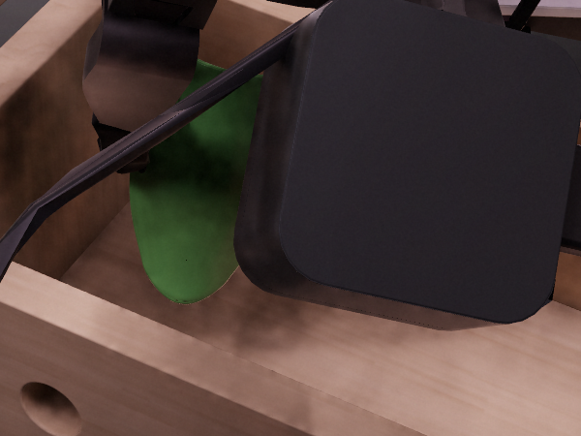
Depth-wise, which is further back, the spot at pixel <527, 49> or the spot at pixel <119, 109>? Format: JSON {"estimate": "spot at pixel <119, 109>"}
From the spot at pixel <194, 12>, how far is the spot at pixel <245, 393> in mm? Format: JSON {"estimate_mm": 81}
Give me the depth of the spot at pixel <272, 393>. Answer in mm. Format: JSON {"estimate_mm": 452}
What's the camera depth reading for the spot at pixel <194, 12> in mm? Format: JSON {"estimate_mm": 428}
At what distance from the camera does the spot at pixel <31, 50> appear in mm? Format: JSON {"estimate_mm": 511}
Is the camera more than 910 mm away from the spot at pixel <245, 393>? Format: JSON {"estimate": false}
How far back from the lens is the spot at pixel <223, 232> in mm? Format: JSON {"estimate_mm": 506}
